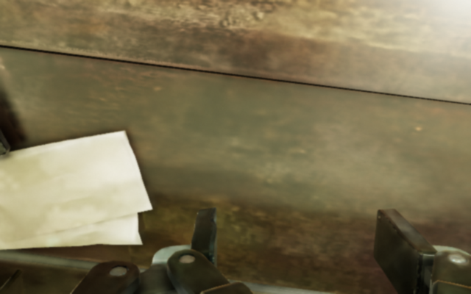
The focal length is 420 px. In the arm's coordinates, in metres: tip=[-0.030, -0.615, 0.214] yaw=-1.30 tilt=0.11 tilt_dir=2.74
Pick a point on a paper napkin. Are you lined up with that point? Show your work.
Paper napkin: pixel (102, 182)
Spot straight below the gripper: (274, 98)
Gap right in the picture ≈ -0.167 m
Gap up in the picture ≈ -0.089 m
Picture right, in the arm's axes = (cos(yaw), sin(yaw)) = (cos(-1.30), sin(-1.30)) = (0.267, -0.964)
Picture up, in the arm's axes = (-sin(yaw), cos(yaw)) = (0.964, 0.267)
Move = gap right × picture right + gap up × picture up = -0.167 × (0.267, -0.964) + (-0.089) × (0.964, 0.267) = (-0.130, 0.137) m
New position = tip + move = (-0.030, -0.615) + (-0.130, 0.137) = (-0.160, -0.478) m
Distance to move = √((-0.130)² + 0.137²) = 0.189 m
Lined up (within 0.02 m)? 0.189 ≥ 0.02, so no
